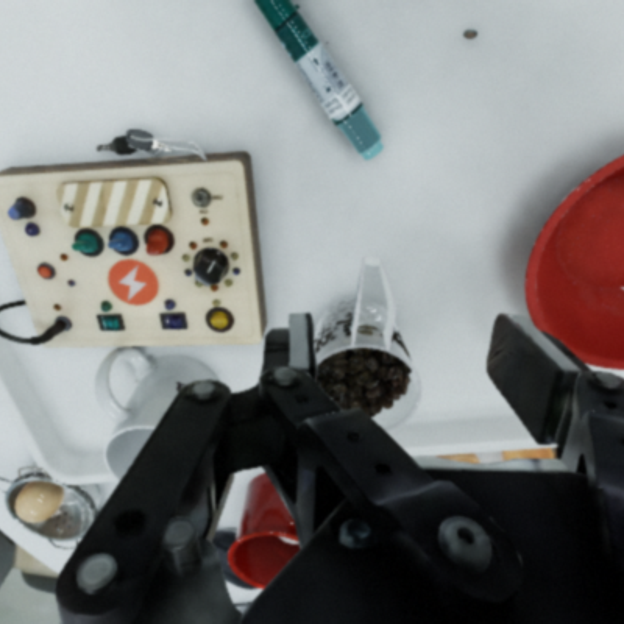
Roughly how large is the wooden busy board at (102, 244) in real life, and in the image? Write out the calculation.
True size ≈ 20.0 cm
Edges: (7, 253), (258, 231)
Size in the image = √((258 − 7)² + (253 − 231)²) = 252 px
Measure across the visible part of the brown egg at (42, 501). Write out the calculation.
True size ≈ 4.7 cm
Edges: (15, 501), (62, 501)
Size in the image = 62 − 15 = 47 px
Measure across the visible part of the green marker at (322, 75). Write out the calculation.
True size ≈ 10.1 cm
Edges: (285, 19), (375, 155)
Size in the image = √((375 − 285)² + (155 − 19)²) = 163 px
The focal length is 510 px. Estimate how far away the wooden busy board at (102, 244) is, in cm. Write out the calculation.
Distance from the camera = focal length × true size / size in the image = 510 × 20.0 / 252 = 40.5 cm
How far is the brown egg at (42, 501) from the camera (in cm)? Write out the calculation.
Distance from the camera = focal length × true size / size in the image = 510 × 4.7 / 47 = 51.0 cm
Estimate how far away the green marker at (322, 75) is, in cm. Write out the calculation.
Distance from the camera = focal length × true size / size in the image = 510 × 10.1 / 163 = 31.6 cm
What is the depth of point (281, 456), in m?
0.120
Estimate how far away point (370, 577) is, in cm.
7.3
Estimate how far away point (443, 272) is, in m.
0.406
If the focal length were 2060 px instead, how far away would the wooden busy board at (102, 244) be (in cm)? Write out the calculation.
Distance from the camera = focal length × true size / size in the image = 2060 × 20.0 / 252 = 163.5 cm
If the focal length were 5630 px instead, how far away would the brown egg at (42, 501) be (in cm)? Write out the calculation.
Distance from the camera = focal length × true size / size in the image = 5630 × 4.7 / 47 = 563.0 cm
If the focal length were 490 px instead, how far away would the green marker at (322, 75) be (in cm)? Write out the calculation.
Distance from the camera = focal length × true size / size in the image = 490 × 10.1 / 163 = 30.4 cm
